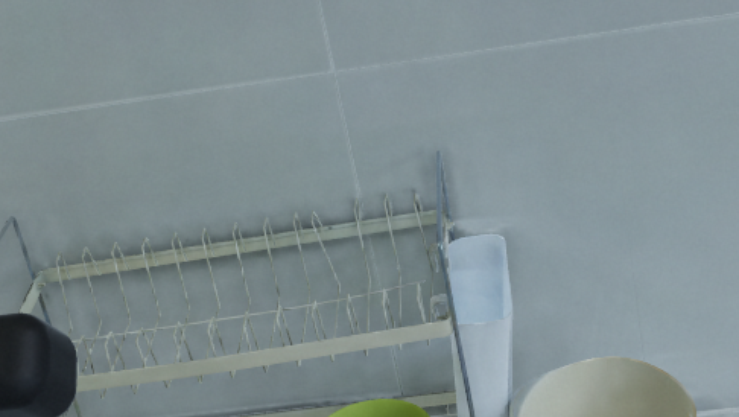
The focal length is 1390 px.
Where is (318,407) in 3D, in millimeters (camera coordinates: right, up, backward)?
(-51, -198, -1390)

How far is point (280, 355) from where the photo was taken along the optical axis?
3.703ft

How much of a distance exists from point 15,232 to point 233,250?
8.03 inches

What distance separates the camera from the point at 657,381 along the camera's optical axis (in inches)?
47.52

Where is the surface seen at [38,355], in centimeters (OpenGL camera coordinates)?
(-11.2, -5.0, -47.4)

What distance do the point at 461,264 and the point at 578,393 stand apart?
15.7cm

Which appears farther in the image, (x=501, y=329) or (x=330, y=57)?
(x=330, y=57)

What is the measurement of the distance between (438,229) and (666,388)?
262mm

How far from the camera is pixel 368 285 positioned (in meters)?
1.275

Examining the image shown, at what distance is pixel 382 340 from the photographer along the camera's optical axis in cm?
112.0

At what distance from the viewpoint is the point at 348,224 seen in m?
1.299

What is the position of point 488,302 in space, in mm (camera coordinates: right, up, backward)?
(111, -87, -1290)

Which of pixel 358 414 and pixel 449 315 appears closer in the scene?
pixel 449 315

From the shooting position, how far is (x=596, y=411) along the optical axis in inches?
49.06

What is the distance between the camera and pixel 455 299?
1286 millimetres

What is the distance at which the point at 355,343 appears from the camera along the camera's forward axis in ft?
3.680

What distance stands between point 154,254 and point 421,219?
0.841 feet

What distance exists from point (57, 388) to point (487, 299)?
834mm

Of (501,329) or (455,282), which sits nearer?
(501,329)

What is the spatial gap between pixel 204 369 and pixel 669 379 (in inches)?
15.63

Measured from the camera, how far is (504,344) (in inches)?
45.44
